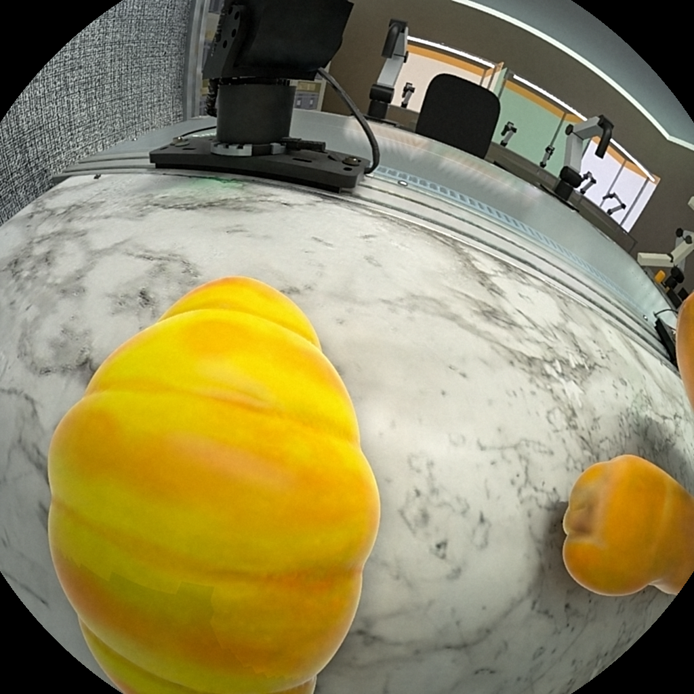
Query: Does pixel (615, 364) or pixel (363, 327) sit farther from the camera?
Result: Pixel (615, 364)
Query: Pixel (619, 305): how much farther than the yellow croissant at (167, 507)?
Result: Roughly 18.1cm
Query: Which one is deeper in the image, the orange bread at (606, 514) or pixel (511, 503)?
Result: Pixel (511, 503)
Query: Which is the far one, pixel (107, 520) or pixel (343, 358)?
Result: Pixel (343, 358)
Query: How far off is pixel (478, 498) from whoever took this picture?
Result: Roughly 7.1cm
